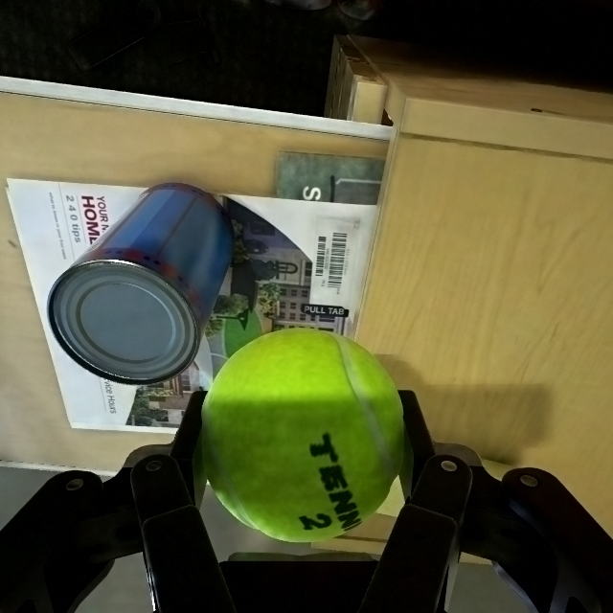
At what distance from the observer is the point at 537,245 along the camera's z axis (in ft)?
0.978

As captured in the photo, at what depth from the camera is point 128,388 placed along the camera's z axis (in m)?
0.408

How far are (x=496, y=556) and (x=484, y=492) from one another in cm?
1.5

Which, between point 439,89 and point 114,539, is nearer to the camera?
point 114,539

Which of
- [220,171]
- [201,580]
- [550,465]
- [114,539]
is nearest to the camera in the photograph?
[201,580]

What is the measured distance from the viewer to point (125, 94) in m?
0.291

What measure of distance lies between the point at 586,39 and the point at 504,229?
2.705 feet

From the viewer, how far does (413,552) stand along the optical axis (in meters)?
0.095

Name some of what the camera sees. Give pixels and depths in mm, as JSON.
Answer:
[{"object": "tennis ball", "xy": [297, 411], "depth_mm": 130}, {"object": "blue tin", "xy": [178, 253], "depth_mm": 245}, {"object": "grey-green document", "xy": [302, 169], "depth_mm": 309}]

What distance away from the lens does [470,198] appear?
0.931 feet

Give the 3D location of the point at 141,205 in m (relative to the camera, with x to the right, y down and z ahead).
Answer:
(-0.094, -0.058, 0.280)

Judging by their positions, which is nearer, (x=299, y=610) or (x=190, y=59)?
(x=299, y=610)

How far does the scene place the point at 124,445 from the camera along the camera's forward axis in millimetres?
450

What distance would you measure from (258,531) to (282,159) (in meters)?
0.431

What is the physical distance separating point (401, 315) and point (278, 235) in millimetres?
98

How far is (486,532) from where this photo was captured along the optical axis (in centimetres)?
12.0

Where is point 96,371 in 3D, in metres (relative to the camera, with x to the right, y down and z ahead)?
(-0.109, 0.034, 0.255)

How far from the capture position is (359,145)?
305mm
